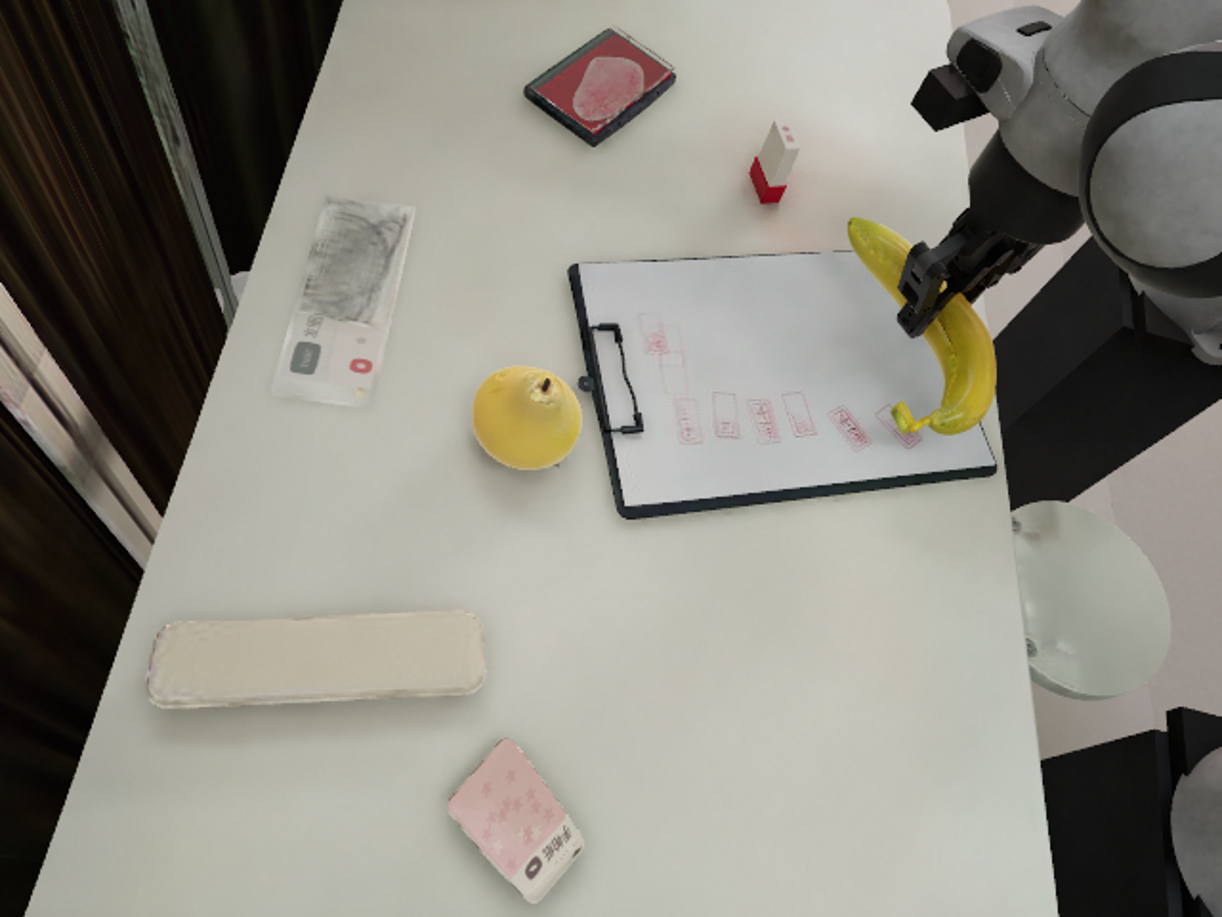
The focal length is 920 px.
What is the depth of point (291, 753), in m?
0.549
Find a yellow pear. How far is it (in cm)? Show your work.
Pixel: (533, 407)
Endpoints: (472, 418), (582, 418)
Apparent span = 582 - 472 = 110 px
Actual span ≈ 7.5 cm
Distance from the camera = focal length · actual span / apparent span = 920 · 7.5 / 110 = 62.7 cm
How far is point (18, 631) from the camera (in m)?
0.645
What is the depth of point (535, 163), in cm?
79.0
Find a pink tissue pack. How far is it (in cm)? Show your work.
Pixel: (505, 778)
Endpoints: (474, 769), (563, 873)
Apparent span = √((563 - 474)² + (873 - 769)²) = 137 px
Actual span ≈ 7.7 cm
Distance from the camera = focal length · actual span / apparent span = 920 · 7.7 / 137 = 51.7 cm
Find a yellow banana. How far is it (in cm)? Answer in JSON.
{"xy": [959, 358], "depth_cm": 63.7}
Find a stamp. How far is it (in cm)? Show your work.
Pixel: (766, 167)
Endpoints: (760, 201), (788, 121)
Apparent span = √((788 - 760)² + (201 - 121)²) = 85 px
Actual span ≈ 7.1 cm
Distance from the camera = focal length · actual span / apparent span = 920 · 7.1 / 85 = 76.8 cm
